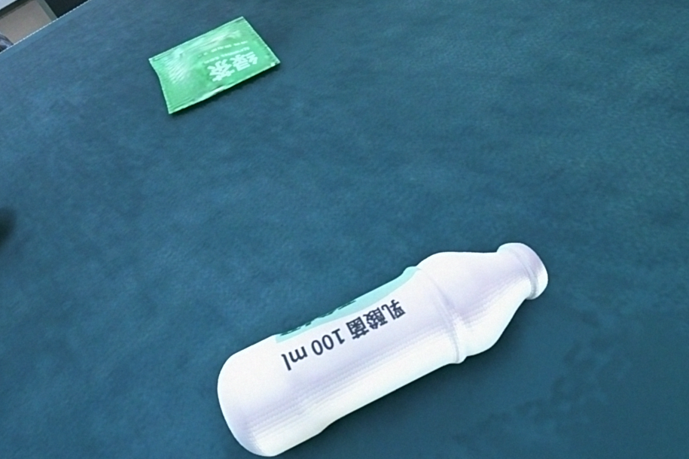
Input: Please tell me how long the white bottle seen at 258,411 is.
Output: Roughly 4.3 in at its longest.
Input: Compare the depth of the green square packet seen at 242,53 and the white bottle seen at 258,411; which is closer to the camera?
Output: The nearer one is the white bottle.
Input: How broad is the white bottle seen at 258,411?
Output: roughly 1.3 in
